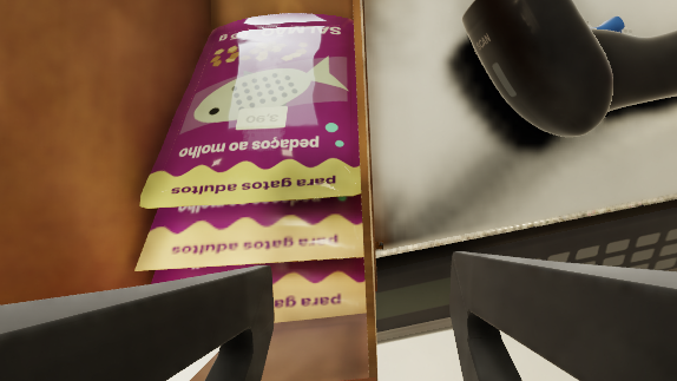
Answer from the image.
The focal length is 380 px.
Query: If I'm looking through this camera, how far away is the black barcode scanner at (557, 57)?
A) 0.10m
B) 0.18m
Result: B
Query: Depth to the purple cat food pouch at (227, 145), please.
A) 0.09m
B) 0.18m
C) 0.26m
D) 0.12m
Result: B
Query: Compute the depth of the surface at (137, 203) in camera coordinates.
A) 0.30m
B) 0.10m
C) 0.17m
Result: C
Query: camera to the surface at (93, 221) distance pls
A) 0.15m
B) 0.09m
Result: A
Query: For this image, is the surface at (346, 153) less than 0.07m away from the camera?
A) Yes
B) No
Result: B
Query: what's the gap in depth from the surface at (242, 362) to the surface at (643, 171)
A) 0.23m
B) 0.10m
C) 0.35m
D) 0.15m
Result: D
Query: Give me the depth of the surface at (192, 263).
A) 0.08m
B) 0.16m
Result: B
